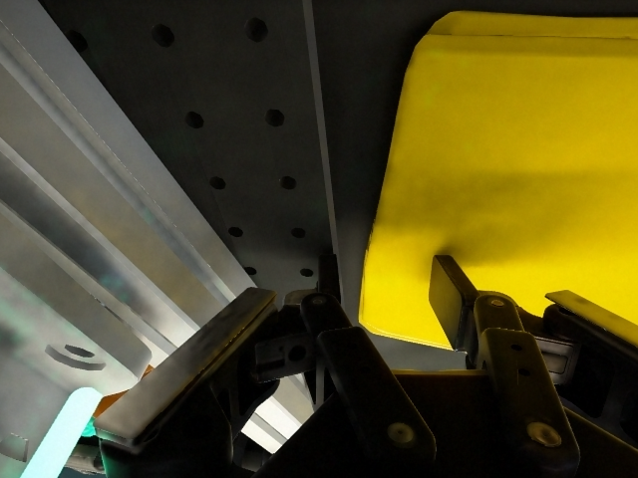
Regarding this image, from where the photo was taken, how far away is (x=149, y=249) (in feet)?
0.427

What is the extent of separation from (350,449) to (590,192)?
0.116 meters

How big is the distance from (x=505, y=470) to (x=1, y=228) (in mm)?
111

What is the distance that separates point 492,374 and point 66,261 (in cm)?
12.4

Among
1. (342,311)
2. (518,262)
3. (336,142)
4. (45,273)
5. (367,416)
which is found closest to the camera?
(367,416)

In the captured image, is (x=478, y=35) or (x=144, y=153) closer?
(x=478, y=35)

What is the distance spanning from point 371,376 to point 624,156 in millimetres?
105

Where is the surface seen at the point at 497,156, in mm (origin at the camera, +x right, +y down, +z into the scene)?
(56, -26, 132)

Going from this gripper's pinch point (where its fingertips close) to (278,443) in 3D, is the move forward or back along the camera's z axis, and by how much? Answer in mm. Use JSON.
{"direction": "forward", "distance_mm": 66}

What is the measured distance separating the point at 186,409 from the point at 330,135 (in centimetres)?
9.6

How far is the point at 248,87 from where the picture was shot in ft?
0.390

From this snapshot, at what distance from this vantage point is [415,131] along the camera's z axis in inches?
5.08

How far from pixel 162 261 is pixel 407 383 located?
0.085 meters

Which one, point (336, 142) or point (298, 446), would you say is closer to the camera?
point (298, 446)

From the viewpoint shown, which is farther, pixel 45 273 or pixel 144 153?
pixel 144 153

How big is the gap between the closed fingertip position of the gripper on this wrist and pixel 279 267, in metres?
0.044

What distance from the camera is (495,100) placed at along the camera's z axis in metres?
0.118

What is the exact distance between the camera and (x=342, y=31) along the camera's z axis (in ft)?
0.384

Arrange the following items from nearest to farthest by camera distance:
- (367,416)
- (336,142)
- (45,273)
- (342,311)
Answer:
1. (367,416)
2. (45,273)
3. (342,311)
4. (336,142)

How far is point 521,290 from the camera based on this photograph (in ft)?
0.596

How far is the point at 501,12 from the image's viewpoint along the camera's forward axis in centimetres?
10.9

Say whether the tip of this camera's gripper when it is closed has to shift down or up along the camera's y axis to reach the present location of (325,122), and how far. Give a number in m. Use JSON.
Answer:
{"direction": "up", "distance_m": 0.052}

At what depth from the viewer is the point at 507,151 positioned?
0.130 meters

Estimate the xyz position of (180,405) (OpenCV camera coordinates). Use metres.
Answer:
(-0.028, 0.034, 0.085)

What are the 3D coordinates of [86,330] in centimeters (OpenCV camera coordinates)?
(-6.1, 2.4, 11.0)

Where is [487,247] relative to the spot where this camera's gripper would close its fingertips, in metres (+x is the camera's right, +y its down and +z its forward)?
(0.039, -0.010, -0.011)

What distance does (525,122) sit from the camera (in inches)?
4.82
